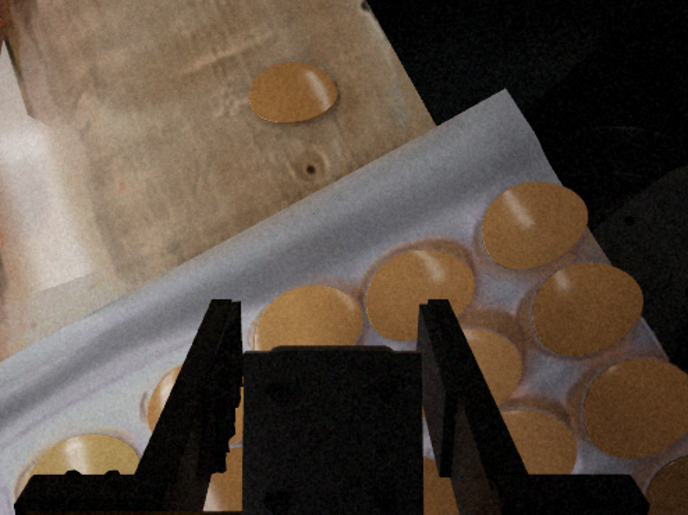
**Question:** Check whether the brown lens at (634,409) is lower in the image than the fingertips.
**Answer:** yep

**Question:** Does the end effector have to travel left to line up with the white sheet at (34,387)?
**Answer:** yep

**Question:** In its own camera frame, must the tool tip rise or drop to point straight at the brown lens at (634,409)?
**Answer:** down

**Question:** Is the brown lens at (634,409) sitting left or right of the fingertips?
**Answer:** right

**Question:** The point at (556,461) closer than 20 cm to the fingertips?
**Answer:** yep

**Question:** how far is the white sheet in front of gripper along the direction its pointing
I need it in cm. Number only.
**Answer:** 4.1

